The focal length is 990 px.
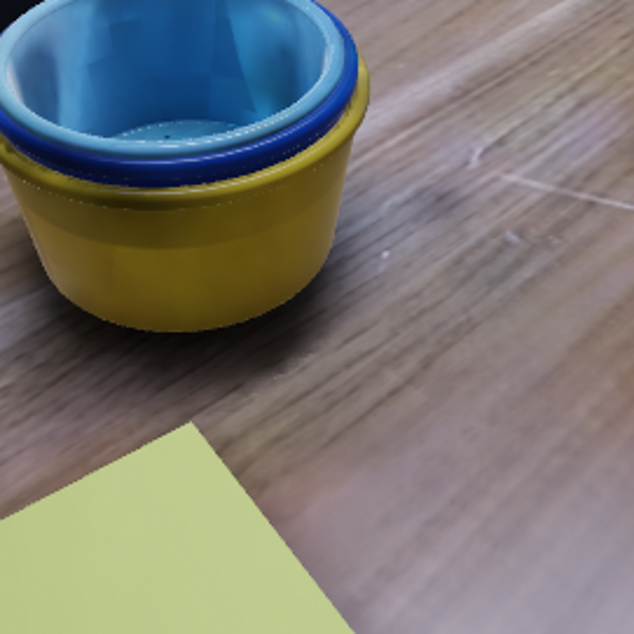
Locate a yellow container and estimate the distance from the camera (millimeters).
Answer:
(284, 218), 209 millimeters

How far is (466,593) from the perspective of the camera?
186 mm

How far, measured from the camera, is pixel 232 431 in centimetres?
21.1

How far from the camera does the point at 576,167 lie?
0.911ft

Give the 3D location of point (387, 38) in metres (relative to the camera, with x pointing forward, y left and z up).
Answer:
(0.327, -0.024, 0.093)

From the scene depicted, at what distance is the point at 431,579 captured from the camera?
188mm

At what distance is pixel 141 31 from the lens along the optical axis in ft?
0.81

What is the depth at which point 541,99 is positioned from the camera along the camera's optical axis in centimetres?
30.2

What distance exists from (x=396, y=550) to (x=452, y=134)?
0.456ft

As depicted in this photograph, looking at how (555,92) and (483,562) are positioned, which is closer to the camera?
(483,562)

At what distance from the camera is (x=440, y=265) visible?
0.815 ft

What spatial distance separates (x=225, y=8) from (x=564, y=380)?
0.397 ft

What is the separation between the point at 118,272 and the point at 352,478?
0.07m

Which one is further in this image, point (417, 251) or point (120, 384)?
point (417, 251)

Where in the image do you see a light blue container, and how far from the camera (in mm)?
[167,40], 249 mm

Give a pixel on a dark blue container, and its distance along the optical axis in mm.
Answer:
(134, 171), 188 mm

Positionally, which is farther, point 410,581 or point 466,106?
point 466,106

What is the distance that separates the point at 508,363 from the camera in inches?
8.89

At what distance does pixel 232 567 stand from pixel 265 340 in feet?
0.20

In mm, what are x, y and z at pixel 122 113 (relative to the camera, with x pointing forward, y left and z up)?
(256, 51, 53)
